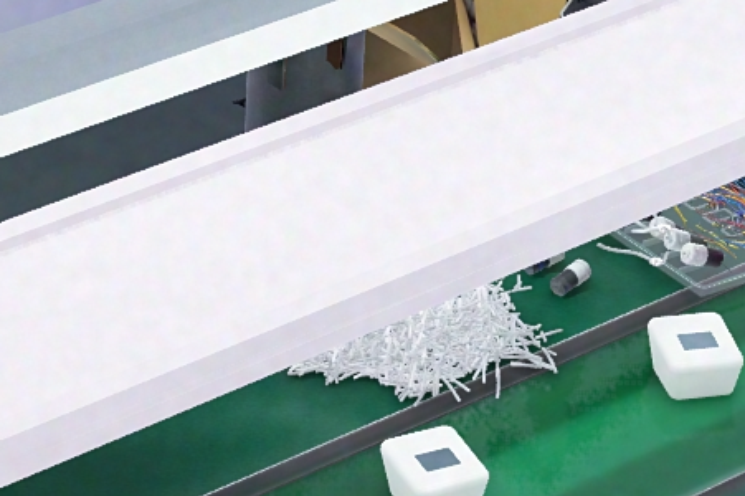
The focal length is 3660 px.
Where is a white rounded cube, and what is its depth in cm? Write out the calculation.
Pixel: (420, 468)
Opposite edges: (390, 486), (480, 463)
Size in the image = sqrt((480 - 390)**2 + (486 - 463)**2) = 93 px
Real size ~ 10.7 cm
Distance from the camera = focal length * real size / size in the image = 3660 * 10.7 / 93 = 421.1 cm
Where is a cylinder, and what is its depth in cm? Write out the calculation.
Pixel: (559, 286)
Opposite edges: (553, 290), (588, 264)
Size in the image = sqrt((588 - 553)**2 + (290 - 264)**2) = 44 px
Real size ~ 5.7 cm
Distance from the camera = focal length * real size / size in the image = 3660 * 5.7 / 44 = 474.1 cm
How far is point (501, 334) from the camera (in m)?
4.39
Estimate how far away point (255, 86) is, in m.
4.93
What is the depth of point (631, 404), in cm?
439.1
